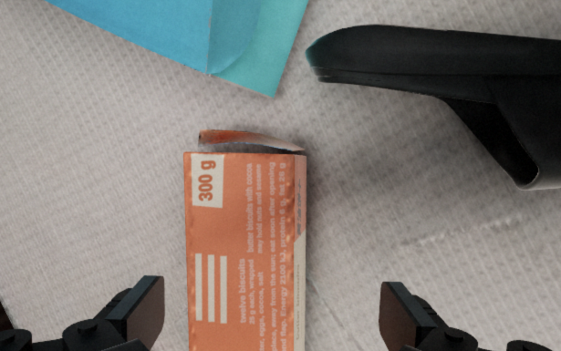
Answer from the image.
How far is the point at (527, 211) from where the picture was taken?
It's about 10.7 in away.
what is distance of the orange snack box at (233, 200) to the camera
10.6 in or so.
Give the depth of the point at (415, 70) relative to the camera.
7.8 in or so.
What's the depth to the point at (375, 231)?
Its depth is about 11.7 in.
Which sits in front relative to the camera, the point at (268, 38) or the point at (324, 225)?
The nearer one is the point at (268, 38).
